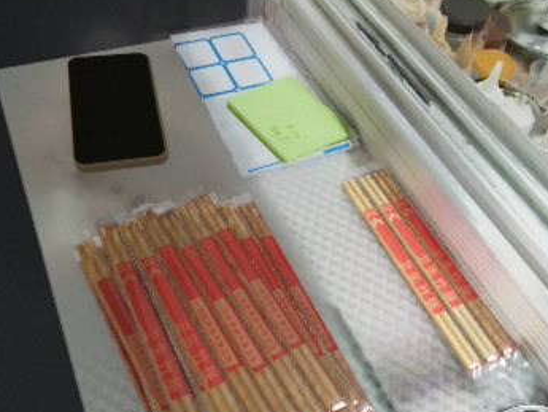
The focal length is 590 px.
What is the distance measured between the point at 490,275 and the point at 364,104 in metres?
0.193

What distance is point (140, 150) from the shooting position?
51.4 centimetres

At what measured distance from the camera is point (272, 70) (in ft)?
1.998

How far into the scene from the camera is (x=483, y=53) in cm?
77.3

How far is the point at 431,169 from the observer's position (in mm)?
471

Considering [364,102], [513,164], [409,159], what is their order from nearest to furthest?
[513,164]
[409,159]
[364,102]

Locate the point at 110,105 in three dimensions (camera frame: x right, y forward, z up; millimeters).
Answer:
(-147, 548, 91)

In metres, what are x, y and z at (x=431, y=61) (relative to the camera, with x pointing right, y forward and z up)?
(0.144, 0.545, 0.133)

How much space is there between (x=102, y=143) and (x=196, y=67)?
0.458 ft

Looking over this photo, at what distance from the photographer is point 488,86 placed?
545 mm

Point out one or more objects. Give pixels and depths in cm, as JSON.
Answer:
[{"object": "label sheet", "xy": [232, 58], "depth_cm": 61.8}, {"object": "black phone", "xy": [102, 104], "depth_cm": 54.9}, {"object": "metal window track", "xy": [469, 182], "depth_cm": 45.3}]

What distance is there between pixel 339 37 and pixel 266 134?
0.419ft

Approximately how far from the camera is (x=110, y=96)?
0.557 m

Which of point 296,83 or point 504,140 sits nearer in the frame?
point 504,140

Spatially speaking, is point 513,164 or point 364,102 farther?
point 364,102

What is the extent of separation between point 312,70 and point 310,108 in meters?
0.068

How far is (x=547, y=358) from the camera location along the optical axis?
0.396 metres

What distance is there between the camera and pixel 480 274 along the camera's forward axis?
441mm
